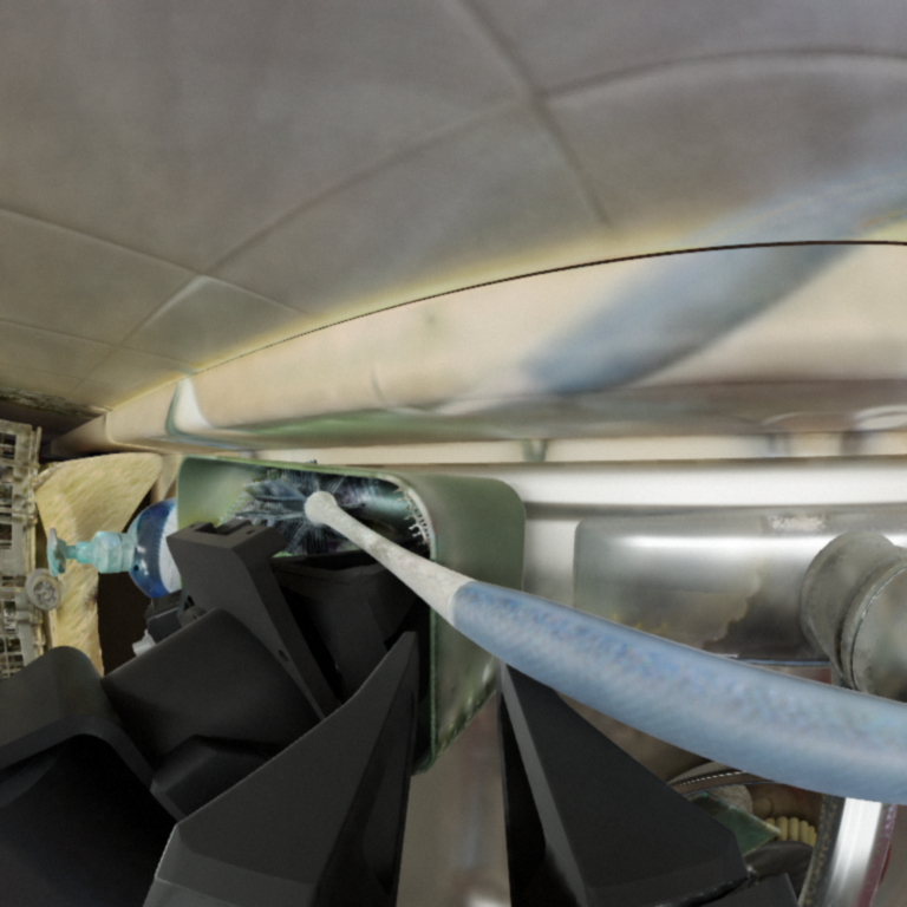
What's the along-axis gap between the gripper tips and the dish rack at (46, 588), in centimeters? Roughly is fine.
About 10 centimeters.
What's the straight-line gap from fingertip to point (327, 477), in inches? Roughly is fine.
About 6 inches.
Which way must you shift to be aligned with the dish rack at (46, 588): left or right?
Left.
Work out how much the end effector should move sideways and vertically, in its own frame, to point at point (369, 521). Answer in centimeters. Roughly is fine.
Left by 5 centimeters, then down by 3 centimeters.
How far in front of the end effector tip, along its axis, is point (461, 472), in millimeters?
About 126 millimeters.
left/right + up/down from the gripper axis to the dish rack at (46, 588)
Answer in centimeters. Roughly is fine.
Left by 33 centimeters, then down by 10 centimeters.
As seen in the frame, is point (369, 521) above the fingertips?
Yes.
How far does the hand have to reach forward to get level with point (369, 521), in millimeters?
About 112 millimeters.
